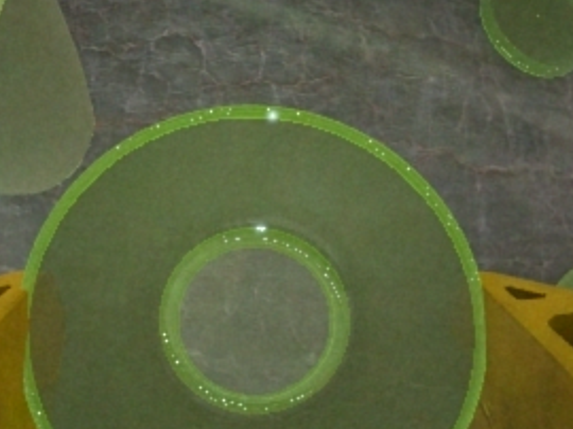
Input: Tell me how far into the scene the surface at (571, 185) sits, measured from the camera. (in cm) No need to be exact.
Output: 22 cm
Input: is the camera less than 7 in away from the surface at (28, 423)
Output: Yes
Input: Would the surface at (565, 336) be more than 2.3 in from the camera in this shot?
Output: Yes
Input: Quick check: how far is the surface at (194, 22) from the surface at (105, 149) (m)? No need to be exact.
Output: 0.07 m
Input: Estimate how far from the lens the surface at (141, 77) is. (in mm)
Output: 213 mm
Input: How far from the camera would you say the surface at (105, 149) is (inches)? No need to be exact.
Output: 8 in
